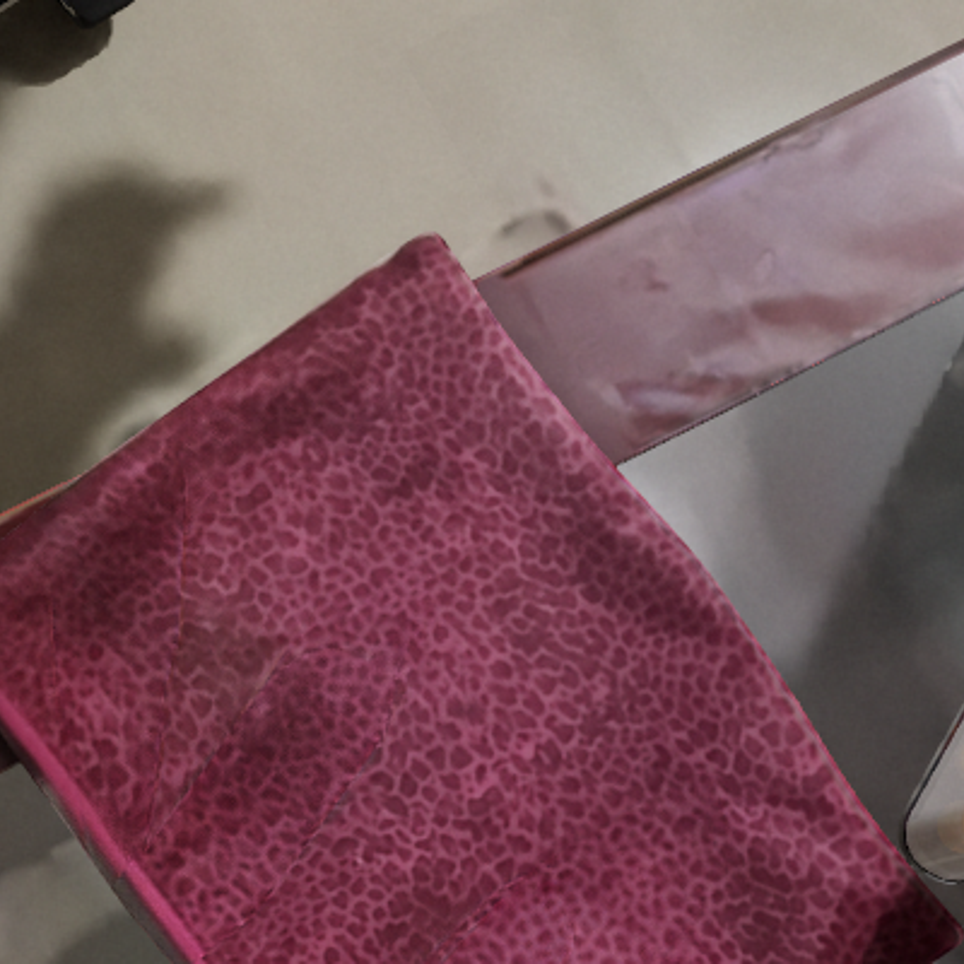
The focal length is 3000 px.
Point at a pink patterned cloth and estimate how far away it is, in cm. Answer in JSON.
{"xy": [266, 637], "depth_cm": 123.7}
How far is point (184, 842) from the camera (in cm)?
122.4
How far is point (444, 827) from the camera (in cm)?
123.9
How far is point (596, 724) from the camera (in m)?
1.247
